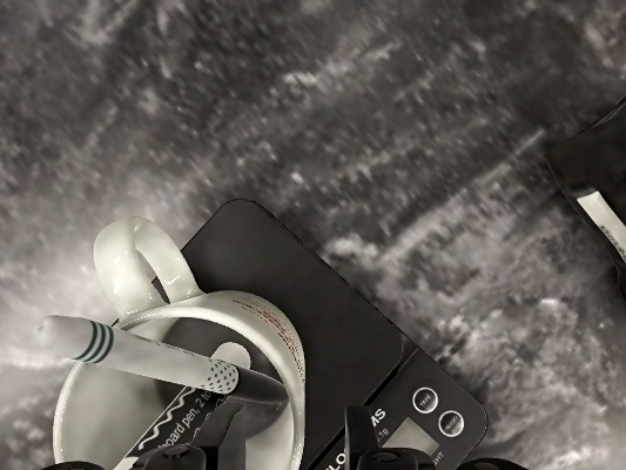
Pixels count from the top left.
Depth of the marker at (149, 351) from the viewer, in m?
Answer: About 0.154m.
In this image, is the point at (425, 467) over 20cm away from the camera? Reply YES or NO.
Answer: NO.
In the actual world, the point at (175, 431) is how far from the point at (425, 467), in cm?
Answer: About 10.5cm.
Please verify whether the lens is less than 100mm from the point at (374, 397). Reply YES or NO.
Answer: NO.
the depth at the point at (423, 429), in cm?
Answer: About 26.1cm.
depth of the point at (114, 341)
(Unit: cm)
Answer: About 14.2cm.
